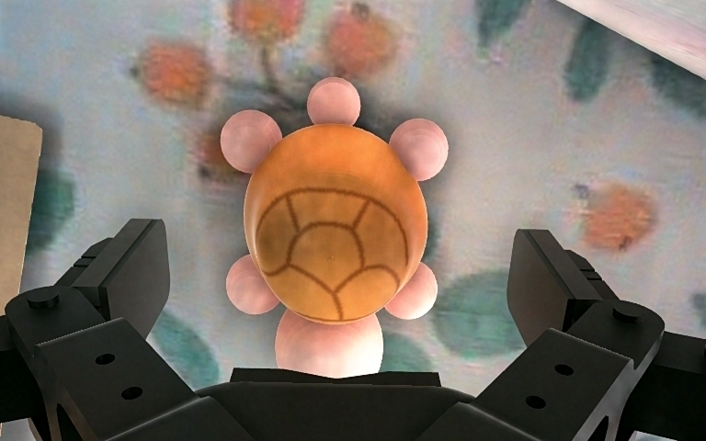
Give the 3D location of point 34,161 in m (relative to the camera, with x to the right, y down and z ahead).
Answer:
(-0.082, -0.015, 0.156)

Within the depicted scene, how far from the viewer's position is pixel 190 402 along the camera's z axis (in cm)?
7.2

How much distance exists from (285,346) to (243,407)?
79mm

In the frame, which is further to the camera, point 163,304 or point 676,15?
point 163,304

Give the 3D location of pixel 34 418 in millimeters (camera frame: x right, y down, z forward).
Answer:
(-55, 34, 105)

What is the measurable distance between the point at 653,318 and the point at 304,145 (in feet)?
0.271

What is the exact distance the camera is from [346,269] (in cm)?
14.0

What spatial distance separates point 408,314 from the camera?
0.164 m

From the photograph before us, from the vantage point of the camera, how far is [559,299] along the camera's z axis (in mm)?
117

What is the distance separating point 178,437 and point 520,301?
97 millimetres

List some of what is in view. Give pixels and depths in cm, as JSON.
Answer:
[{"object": "small orange toy turtle", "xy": [328, 228], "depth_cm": 13.7}]

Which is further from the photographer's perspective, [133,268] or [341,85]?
[341,85]

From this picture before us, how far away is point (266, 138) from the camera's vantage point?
14.8cm

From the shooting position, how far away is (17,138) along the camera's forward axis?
0.501 feet

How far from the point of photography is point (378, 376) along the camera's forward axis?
0.297ft

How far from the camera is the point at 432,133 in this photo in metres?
0.149

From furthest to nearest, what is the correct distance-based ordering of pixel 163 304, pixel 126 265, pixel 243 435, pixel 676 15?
pixel 163 304
pixel 126 265
pixel 676 15
pixel 243 435
